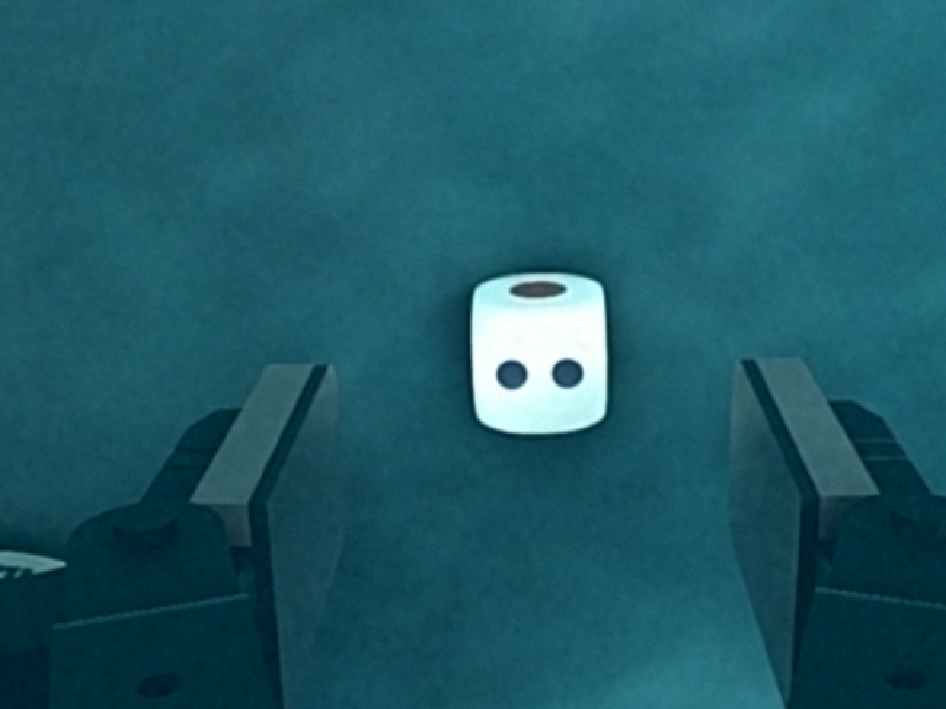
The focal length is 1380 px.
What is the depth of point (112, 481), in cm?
20.2
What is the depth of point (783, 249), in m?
0.190
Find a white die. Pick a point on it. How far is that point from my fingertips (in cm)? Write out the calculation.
Where the fingertips would meet: at (534, 461), depth ≈ 14.9 cm
White die: at (529, 363), depth ≈ 17.7 cm
Ahead = object depth - fingertip depth = 17.7 - 14.9 = 2.8 cm
Right of the fingertips ≈ -0.1 cm
Down from the fingertips ≈ -1.0 cm
Distance = sqrt(ahead^2 + right^2 + down^2) = sqrt(2.8^2 + (-0.1)^2 + (-1.0)^2) = 3.0 cm
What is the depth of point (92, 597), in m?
0.099
